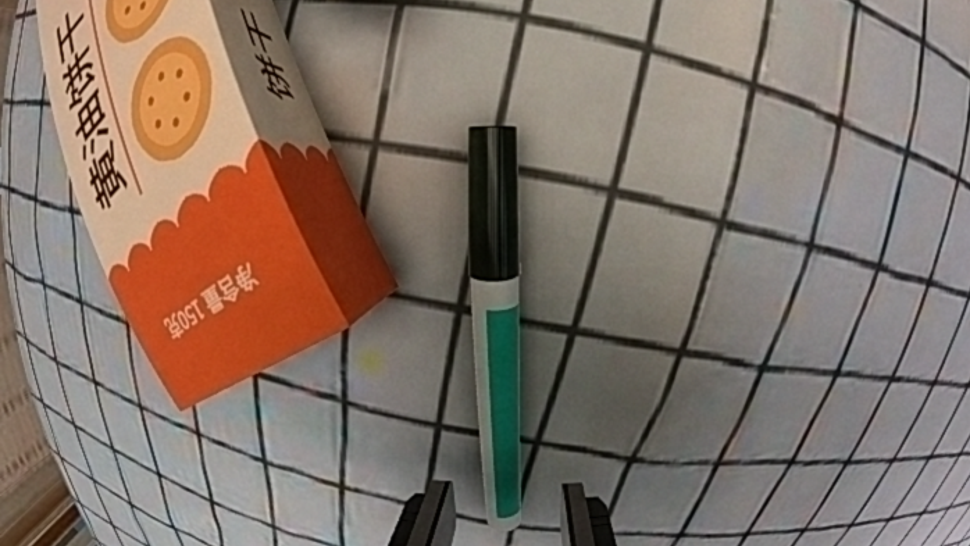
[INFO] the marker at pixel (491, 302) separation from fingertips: 7.2 cm
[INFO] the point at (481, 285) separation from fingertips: 7.7 cm
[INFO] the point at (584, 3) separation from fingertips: 16.4 cm
